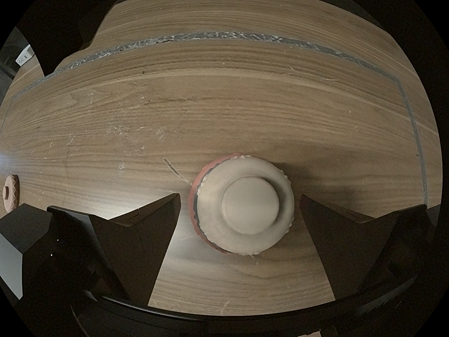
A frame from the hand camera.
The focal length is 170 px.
What two moves in the plane at right angles to the fingers would put the TCP in line with the surface at x=174, y=175? -> left 0.059m, up 0.001m
lateral/vertical alignment correction for the surface at x=150, y=61 -> left 0.116m, up 0.135m
tool tip to the surface at x=260, y=10, in tool frame -> right 0.048m, up 0.259m, forward 0.197m
